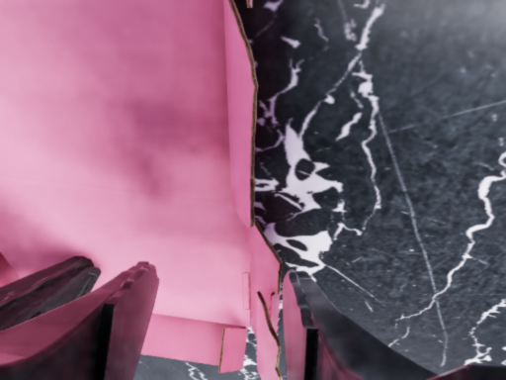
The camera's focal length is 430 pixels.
Prompt: gap between jaw tips and point column 203, row 316? Round it.
Response: 11 cm from the fingertips.

Prompt: distance left right from fingers to point column 435, row 131? Round it.
Response: Approximately 6 cm right.

Prompt: Determine whether point column 66, row 170 is positioned to the right of the gripper in the frame. Reply YES or NO.
Response: NO

Prompt: What advance is still needed to bring the fingertips level with point column 435, row 131? Round it.
Response: 2 cm or so.

